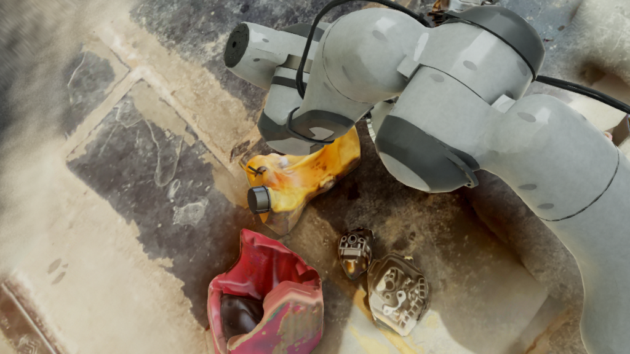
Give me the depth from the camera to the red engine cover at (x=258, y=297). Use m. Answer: ~1.77 m
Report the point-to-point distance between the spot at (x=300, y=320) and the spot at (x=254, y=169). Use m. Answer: ~0.28 m
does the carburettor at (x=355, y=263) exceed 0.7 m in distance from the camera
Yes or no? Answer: yes
